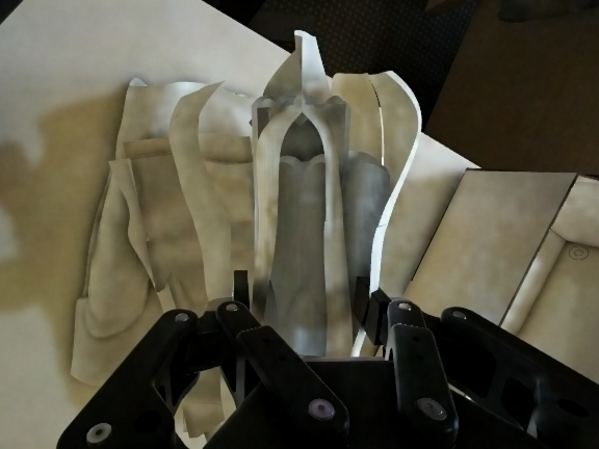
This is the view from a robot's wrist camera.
Seen from the camera, the cloth at (339, 213) lies at a depth of 15 centimeters.
The z-distance from the camera to the spot at (493, 125) is 104 centimeters.
The z-distance from the camera to the spot at (546, 246) is 57 centimeters.
In camera coordinates, the spot at (398, 271) has a depth of 45 centimeters.
Ranking the spot at (88, 193) and the spot at (155, 391) by depth, the farther comes out as the spot at (88, 193).
The depth of the spot at (380, 395) is 9 centimeters.
Looking through the camera, the spot at (496, 437) is about 8 centimeters away.
The distance from the cloth at (339, 213) to the spot at (380, 395) is 8 centimeters.
